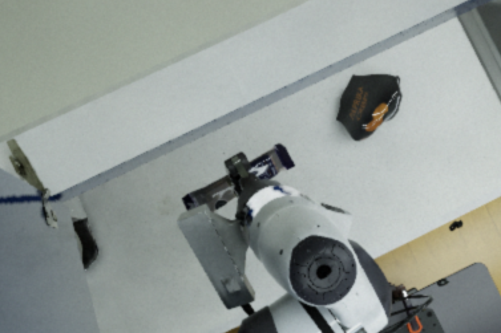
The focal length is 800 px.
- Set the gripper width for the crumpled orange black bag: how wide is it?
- The estimated width of the crumpled orange black bag is 0.13 m.
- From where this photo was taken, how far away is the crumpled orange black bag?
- Relative to the camera, the crumpled orange black bag sits at a depth of 1.70 m.
